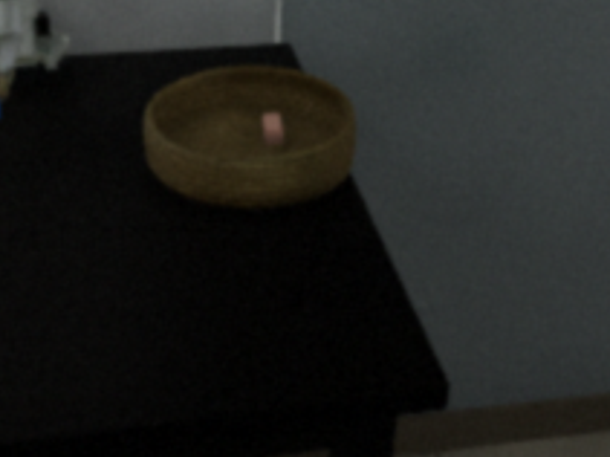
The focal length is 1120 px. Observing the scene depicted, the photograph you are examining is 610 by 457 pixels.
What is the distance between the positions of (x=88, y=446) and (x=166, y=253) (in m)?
0.232

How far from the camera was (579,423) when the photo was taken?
189.4 cm

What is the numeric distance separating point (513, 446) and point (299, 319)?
3.496 ft

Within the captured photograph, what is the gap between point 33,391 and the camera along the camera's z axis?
2.702 feet

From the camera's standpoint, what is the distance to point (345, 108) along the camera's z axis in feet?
3.697

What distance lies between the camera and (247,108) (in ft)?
3.967

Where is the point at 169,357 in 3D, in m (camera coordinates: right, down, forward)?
(-0.106, 0.100, 0.865)

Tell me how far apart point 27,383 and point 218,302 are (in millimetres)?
175

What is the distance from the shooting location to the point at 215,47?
4.441 ft

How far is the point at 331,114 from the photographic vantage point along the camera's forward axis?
1166 millimetres

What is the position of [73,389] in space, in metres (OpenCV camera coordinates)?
(-0.173, 0.120, 0.828)

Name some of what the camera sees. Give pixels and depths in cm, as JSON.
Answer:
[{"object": "round woven container", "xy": [212, 122], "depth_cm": 118.2}]

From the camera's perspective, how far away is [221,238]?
1007mm

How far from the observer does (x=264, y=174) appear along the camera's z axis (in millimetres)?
1025
